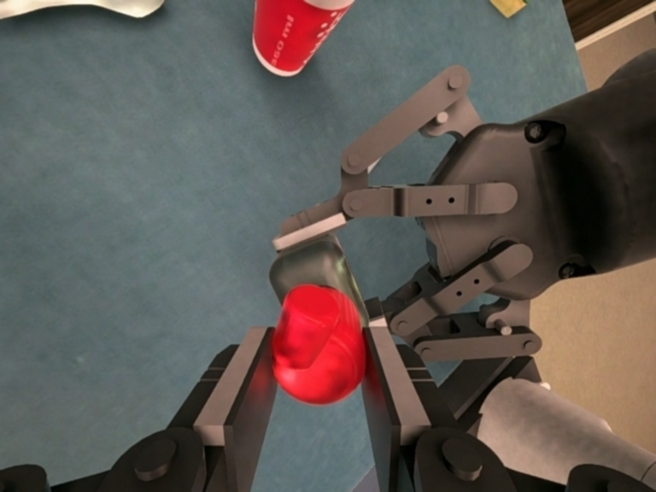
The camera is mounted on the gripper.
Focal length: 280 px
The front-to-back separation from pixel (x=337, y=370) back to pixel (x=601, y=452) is 8.2 inches.
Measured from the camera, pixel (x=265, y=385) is 2.7 inches away.
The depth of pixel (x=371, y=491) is 17.2 inches.
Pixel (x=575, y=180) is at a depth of 4.0 inches.
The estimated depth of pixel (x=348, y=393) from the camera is 3.0 inches.
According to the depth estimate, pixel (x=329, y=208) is 5.1 inches from the camera.
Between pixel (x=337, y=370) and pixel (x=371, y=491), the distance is 20.3 inches.
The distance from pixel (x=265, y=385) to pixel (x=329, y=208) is 3.2 inches.
